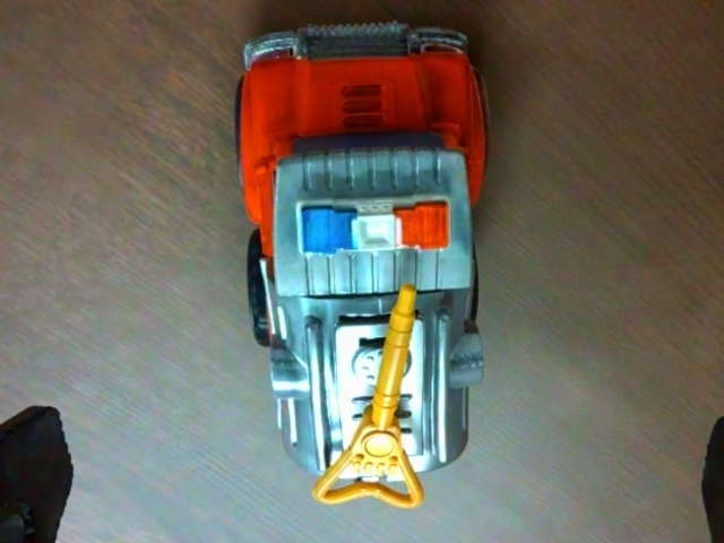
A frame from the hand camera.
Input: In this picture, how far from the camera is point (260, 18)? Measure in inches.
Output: 7.2 in
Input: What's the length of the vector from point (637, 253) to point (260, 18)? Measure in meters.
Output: 0.133 m
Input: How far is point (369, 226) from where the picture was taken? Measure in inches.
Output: 5.2 in
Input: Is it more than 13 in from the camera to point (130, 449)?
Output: no
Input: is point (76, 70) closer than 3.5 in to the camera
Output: no
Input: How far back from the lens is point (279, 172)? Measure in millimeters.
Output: 134 mm
